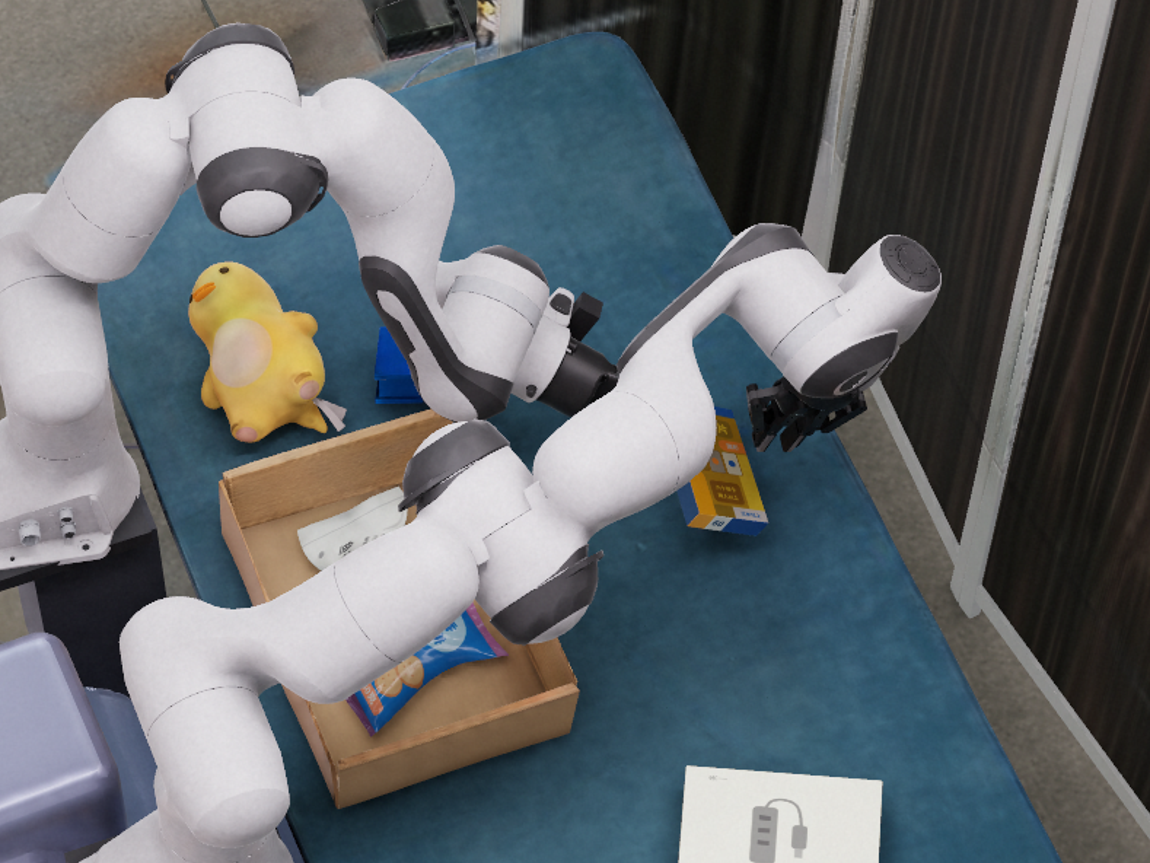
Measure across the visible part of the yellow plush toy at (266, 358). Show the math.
True span ≈ 17.4 cm
Edges: (253, 271), (277, 427)
Apparent span = √((277 - 253)² + (427 - 271)²) = 158 px
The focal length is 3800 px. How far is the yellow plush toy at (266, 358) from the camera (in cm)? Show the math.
Distance = focal length × true span / apparent span = 3800 × 17.4 / 158 = 418.5 cm
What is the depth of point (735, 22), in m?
4.68
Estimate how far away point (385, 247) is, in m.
3.66
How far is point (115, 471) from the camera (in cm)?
399.0
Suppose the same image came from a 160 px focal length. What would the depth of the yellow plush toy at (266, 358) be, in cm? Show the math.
Distance = focal length × true span / apparent span = 160 × 17.4 / 158 = 17.6 cm
